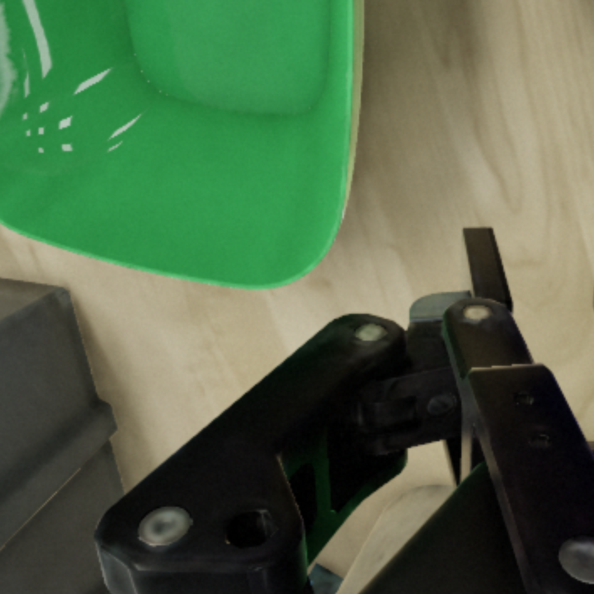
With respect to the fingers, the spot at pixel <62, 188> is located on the left.
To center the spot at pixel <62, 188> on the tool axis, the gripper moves 19 cm left and 4 cm down.
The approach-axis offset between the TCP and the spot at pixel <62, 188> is 16 cm.
